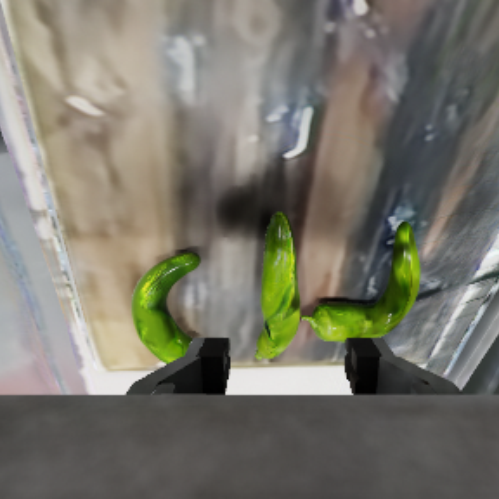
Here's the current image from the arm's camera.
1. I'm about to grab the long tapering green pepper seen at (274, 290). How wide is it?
3.2 cm.
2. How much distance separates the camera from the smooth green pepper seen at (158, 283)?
25.4 cm.
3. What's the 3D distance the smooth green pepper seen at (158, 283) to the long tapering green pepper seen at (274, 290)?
9.7 cm.
